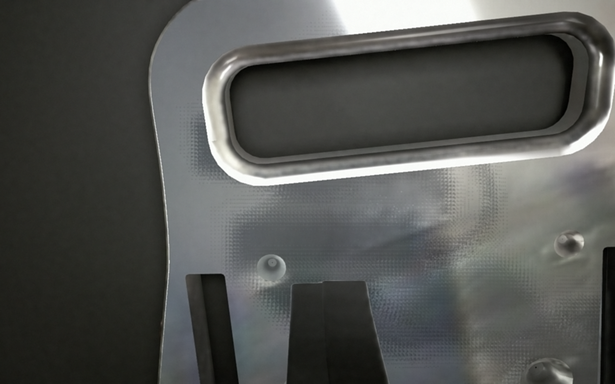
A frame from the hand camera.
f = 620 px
lateral gap from the fingertips to point x=14, y=111:
Left: 8.7 centimeters.
point x=180, y=107 distance from lens:
15.9 centimeters.
end-effector offset to point x=141, y=6:
Left: 4.9 centimeters, then up: 5.0 centimeters, then forward: 9.8 centimeters.
end effector approach distance point x=14, y=111:
9.7 centimeters.
fingers-to-point x=180, y=107 vertical offset, tool frame:
Up: 2.5 centimeters.
